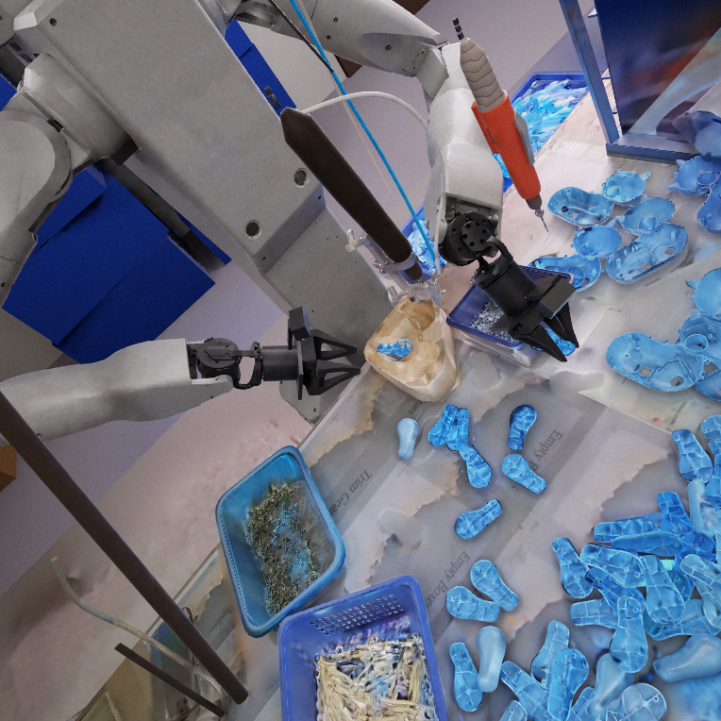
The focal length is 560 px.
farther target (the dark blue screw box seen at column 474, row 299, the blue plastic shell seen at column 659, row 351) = the dark blue screw box
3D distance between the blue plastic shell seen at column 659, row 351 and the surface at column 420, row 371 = 0.36 meters
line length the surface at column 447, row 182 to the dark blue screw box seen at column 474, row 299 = 0.25 meters
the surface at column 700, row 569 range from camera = 0.60 meters
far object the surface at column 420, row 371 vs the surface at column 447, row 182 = the surface at column 420, row 371
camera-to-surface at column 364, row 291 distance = 1.20 meters
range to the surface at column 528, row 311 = 0.74 meters
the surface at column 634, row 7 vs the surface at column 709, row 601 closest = the surface at column 709, row 601
